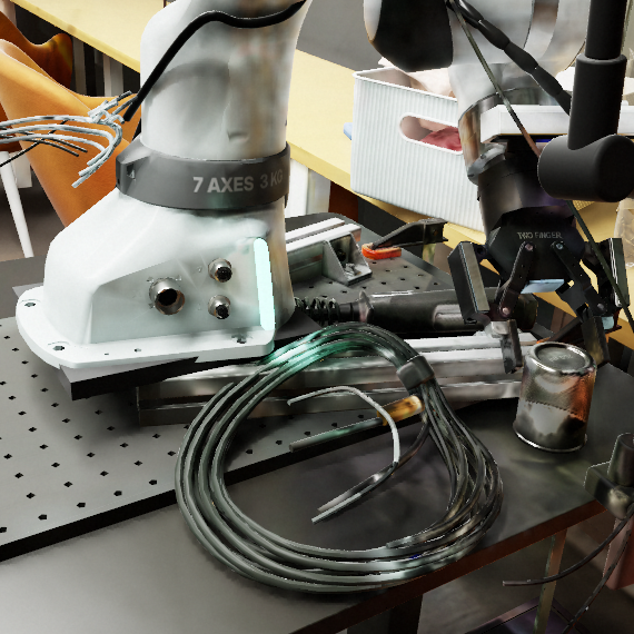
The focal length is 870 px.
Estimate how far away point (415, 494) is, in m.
0.620
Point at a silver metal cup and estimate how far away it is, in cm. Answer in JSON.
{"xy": [546, 426], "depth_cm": 67.0}
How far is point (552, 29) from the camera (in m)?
0.644
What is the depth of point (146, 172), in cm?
62.9
